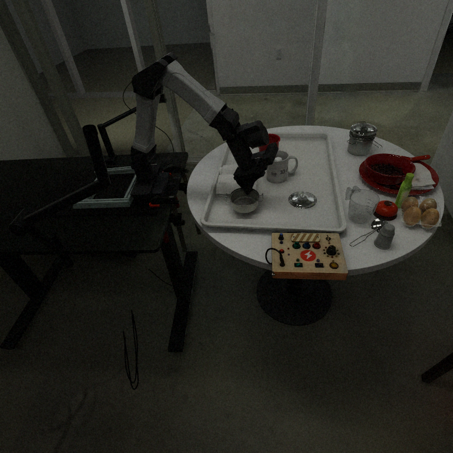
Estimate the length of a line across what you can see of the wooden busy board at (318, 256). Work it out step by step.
Real size ≈ 19.4 cm
Edge pixels: (271, 256), (344, 256)
Size in pixels = 344 − 271 = 73 px
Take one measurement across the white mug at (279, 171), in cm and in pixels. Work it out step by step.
Real size ≈ 11.6 cm
Edge pixels: (272, 182), (290, 155)
Size in pixels = √((290 − 272)² + (182 − 155)²) = 32 px
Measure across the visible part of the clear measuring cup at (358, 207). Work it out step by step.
Real size ≈ 10.9 cm
Edge pixels: (353, 222), (365, 189)
Size in pixels = √((365 − 353)² + (222 − 189)²) = 35 px
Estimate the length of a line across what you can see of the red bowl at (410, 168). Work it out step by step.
Real size ≈ 15.7 cm
Edge pixels: (367, 168), (415, 168)
Size in pixels = 415 − 367 = 48 px
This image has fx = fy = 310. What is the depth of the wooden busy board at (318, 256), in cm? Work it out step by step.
Depth = focal length × real size ÷ size in pixels = 310 × 19.4 ÷ 73 = 82.4 cm
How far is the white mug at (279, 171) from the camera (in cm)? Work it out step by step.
Depth = focal length × real size ÷ size in pixels = 310 × 11.6 ÷ 32 = 112.4 cm
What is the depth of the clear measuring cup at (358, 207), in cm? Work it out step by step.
Depth = focal length × real size ÷ size in pixels = 310 × 10.9 ÷ 35 = 96.5 cm
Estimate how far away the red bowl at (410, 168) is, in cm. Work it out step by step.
Depth = focal length × real size ÷ size in pixels = 310 × 15.7 ÷ 48 = 101.4 cm
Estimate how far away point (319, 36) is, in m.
1.88
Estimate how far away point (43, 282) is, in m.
1.77
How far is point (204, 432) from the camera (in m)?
1.22
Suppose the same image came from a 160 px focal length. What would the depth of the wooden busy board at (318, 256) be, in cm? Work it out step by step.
Depth = focal length × real size ÷ size in pixels = 160 × 19.4 ÷ 73 = 42.5 cm
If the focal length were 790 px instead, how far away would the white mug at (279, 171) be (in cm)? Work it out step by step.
Depth = focal length × real size ÷ size in pixels = 790 × 11.6 ÷ 32 = 286.4 cm
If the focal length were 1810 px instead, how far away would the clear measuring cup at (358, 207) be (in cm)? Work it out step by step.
Depth = focal length × real size ÷ size in pixels = 1810 × 10.9 ÷ 35 = 563.7 cm
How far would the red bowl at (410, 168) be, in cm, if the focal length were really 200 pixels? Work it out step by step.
Depth = focal length × real size ÷ size in pixels = 200 × 15.7 ÷ 48 = 65.4 cm
